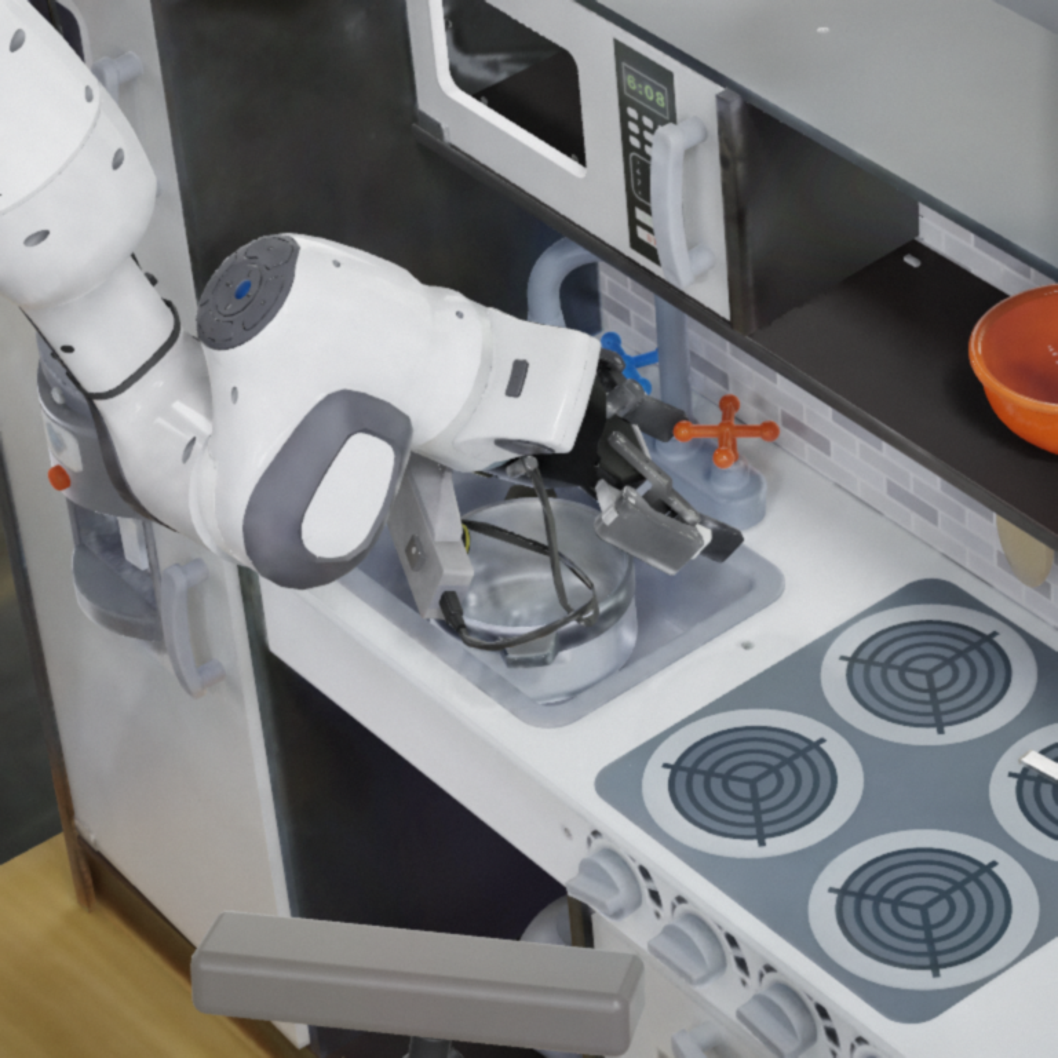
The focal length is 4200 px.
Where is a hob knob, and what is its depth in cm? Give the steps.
Position in the image: (681, 937)
Endpoints: (665, 925), (719, 979)
Size in the image = sqrt((719 - 665)^2 + (979 - 925)^2) = 76 px
Actual size ≈ 4.0 cm
Depth = focal length * actual size / size in the image = 4200 * 4.0 / 76 = 221.1 cm
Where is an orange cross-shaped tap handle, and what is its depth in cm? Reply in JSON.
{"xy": [726, 441], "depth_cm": 237.2}
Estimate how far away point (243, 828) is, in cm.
263.2
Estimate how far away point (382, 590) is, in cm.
238.3
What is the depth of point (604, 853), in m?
2.261
